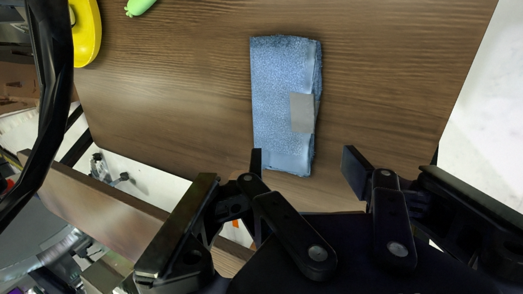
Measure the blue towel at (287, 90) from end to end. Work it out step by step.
Physical size ≈ 16.4 cm
Opposite edges: (285, 35), (290, 173)
Apparent size = √((290 − 285)² + (173 − 35)²) = 138 px
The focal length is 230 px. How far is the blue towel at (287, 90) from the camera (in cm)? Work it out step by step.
Depth = focal length × physical size ÷ apparent size = 230 × 16.4 ÷ 138 = 27.3 cm
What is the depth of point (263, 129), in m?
0.304
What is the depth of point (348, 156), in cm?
15.6
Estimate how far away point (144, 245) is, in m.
0.330
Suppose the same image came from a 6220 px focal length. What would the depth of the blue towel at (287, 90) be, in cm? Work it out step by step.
Depth = focal length × physical size ÷ apparent size = 6220 × 16.4 ÷ 138 = 739.2 cm
